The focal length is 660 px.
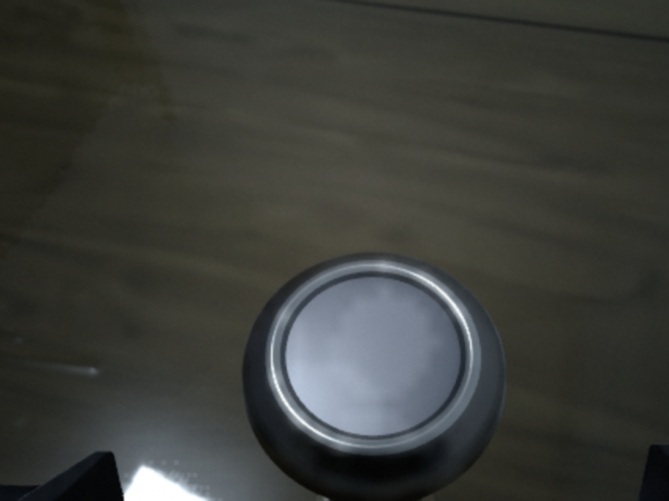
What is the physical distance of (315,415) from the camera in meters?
0.143

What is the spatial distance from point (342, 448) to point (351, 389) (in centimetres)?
1.4

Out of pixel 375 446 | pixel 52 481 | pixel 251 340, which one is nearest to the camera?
pixel 52 481

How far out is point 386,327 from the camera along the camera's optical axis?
155 mm

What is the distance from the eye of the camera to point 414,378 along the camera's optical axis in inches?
5.79

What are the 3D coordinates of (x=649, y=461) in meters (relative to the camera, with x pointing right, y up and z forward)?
(0.051, -0.034, 0.105)

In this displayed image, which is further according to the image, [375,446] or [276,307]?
[276,307]

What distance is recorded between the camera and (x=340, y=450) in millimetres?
138

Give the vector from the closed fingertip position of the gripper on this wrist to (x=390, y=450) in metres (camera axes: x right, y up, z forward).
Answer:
(0.005, -0.003, 0.026)

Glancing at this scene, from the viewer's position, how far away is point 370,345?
0.152 meters

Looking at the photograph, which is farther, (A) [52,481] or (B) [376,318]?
(B) [376,318]

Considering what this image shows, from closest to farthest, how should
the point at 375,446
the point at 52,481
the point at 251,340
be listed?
the point at 52,481
the point at 375,446
the point at 251,340

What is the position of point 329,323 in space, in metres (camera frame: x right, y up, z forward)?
(-0.001, -0.017, 0.156)

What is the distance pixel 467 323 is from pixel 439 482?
0.036 meters

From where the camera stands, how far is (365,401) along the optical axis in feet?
0.474

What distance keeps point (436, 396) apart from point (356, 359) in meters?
0.020

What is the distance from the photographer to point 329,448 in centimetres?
13.8

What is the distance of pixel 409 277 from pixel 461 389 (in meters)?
0.031

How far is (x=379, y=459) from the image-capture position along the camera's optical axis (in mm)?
137

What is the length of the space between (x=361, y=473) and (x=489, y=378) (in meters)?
0.036

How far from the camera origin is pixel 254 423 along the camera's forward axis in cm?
14.8

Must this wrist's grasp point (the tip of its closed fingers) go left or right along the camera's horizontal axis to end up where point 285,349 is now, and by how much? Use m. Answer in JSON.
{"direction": "left", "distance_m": 0.018}

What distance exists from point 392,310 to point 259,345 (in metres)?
0.033

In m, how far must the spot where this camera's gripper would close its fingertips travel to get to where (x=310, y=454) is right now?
0.031

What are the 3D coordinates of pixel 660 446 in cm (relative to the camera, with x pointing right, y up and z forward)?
(5.1, -3.1, 10.1)

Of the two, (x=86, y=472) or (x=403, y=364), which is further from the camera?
(x=403, y=364)
